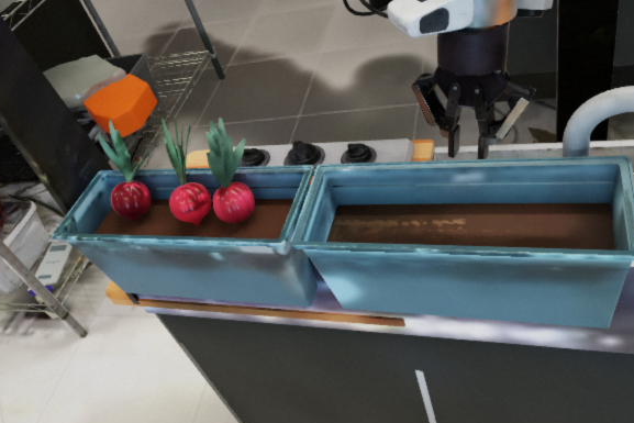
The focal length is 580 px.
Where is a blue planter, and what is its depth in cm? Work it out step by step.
Location: (378, 224)
Endpoints: (466, 159), (470, 317)
Apparent span = sqrt((470 - 466)**2 + (317 - 159)**2) = 158 px
Real span ~ 14.1 cm
Distance = focal length * real span / apparent span = 580 * 14.1 / 158 = 51.8 cm
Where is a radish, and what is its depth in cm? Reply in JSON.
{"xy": [186, 206], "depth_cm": 56.9}
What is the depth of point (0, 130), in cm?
179.4
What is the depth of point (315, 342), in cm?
71.1
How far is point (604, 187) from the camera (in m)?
0.467
